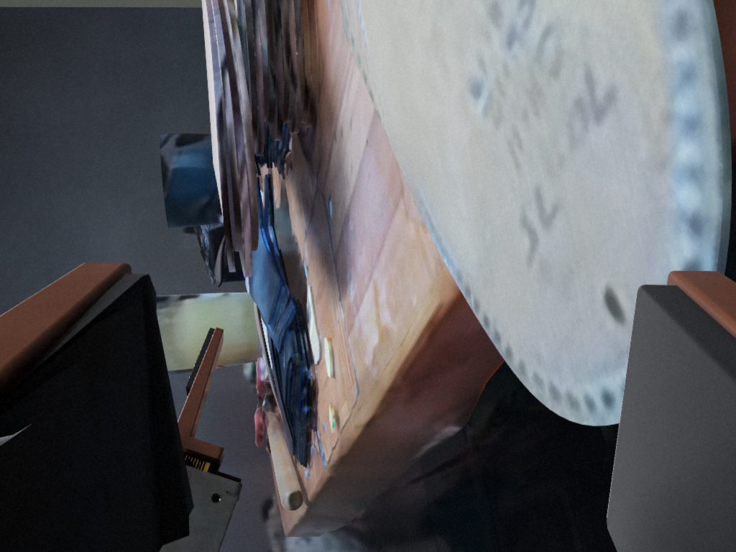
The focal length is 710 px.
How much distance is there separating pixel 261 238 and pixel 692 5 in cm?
54.3

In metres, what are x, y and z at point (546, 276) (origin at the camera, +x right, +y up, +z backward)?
(0.040, 0.000, -0.159)

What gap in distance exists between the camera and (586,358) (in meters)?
0.144

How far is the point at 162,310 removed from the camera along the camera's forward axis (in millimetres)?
952

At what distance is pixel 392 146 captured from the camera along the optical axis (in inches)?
10.99

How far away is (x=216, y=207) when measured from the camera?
98.2 cm

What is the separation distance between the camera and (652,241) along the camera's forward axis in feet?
0.394

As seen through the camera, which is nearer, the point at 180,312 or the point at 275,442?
the point at 275,442

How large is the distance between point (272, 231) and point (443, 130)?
43.7cm

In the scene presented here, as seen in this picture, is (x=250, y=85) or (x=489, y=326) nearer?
(x=489, y=326)

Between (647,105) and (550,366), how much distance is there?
0.064 metres

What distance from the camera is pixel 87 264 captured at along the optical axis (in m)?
0.063

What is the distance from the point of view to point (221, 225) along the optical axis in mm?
1156

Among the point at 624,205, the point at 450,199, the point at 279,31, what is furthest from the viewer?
the point at 279,31

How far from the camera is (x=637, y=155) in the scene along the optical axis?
123 mm

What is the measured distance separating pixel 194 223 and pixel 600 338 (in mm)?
914

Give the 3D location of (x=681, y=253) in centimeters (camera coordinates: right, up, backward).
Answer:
(5.0, 0.4, -11.3)
